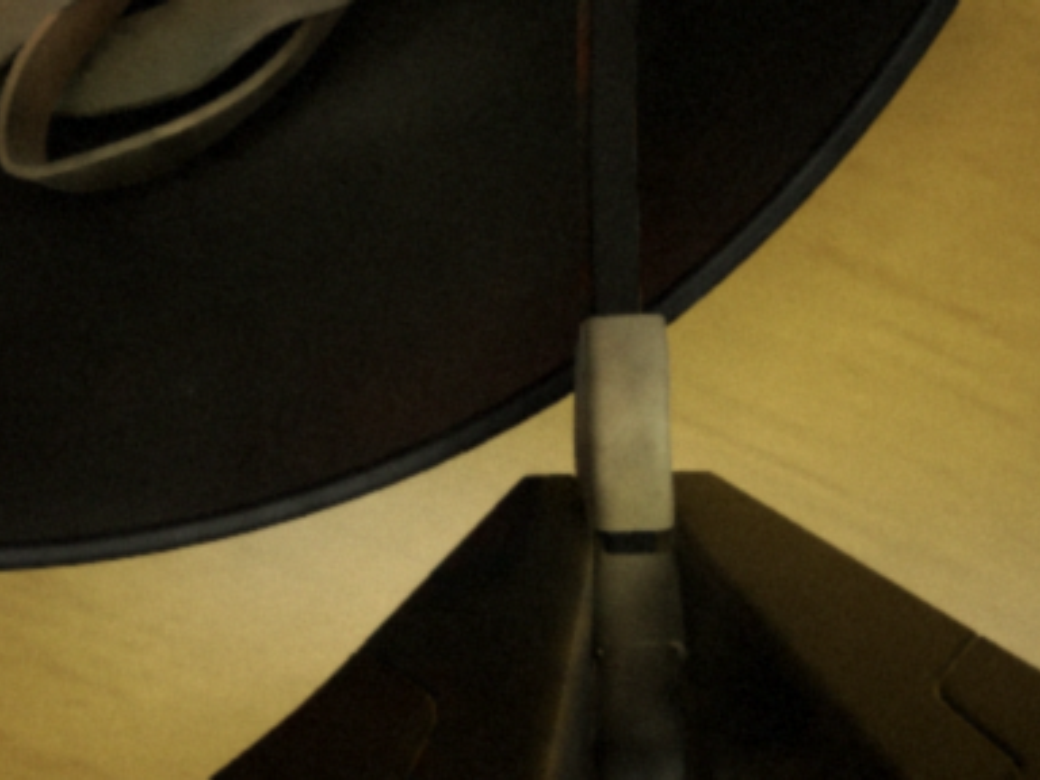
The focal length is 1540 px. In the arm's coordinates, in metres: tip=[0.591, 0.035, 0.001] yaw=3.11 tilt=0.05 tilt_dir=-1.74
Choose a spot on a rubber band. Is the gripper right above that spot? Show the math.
Rubber band: pixel (142, 52)
Going straight down, the gripper lands at: (550, 256)
Gap right in the picture ≈ -0.043 m
Gap up in the picture ≈ 0.028 m
Picture right, in the arm's axes = (cos(yaw), sin(yaw)) = (cos(3.11), sin(3.11)) = (-1.000, 0.032)
Picture up, in the arm's axes = (-sin(yaw), cos(yaw)) = (-0.032, -1.000)
Move = gap right × picture right + gap up × picture up = -0.043 × (-1.000, 0.032) + 0.028 × (-0.032, -1.000) = (0.042, -0.029) m
Target = tip + move = (0.591, 0.035) + (0.042, -0.029) = (0.633, 0.006) m
Length of the move = √(0.042² + (-0.029)²) = 0.051 m
Lined up (within 0.02 m)? 0.051 ≥ 0.02, so no
